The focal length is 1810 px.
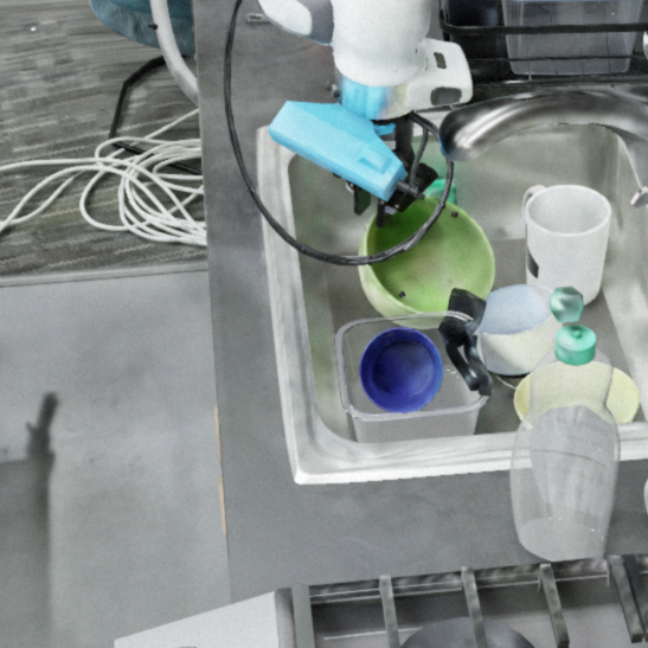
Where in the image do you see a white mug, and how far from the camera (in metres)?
(553, 262), 1.884 metres

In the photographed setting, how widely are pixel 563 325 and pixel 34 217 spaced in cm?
162.3

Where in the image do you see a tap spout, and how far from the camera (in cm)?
(564, 107), 163.7 cm

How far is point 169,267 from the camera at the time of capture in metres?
3.187

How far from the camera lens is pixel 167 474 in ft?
9.183

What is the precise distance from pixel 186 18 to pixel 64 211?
0.467 m

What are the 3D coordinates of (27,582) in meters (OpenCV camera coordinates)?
(-0.432, 0.377, 2.639)

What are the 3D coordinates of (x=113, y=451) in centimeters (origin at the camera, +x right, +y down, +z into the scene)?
(-33.1, 20.1, 284.1)

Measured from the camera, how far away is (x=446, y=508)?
1.536m

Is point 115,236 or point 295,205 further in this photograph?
point 115,236

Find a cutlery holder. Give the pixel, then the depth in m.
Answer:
(466, 2), 1.878 m

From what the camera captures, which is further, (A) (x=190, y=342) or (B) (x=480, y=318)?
(A) (x=190, y=342)

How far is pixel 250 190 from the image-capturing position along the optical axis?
1680mm

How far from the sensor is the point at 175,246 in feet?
10.620

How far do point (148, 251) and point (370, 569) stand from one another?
1.808 m

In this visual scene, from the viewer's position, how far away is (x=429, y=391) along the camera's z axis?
5.793ft

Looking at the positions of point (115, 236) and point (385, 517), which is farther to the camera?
point (115, 236)

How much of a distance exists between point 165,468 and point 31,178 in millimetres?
844

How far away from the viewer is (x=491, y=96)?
1949 millimetres

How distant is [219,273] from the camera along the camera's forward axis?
1.790 meters

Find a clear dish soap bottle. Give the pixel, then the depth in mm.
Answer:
[568,473], 1415 mm
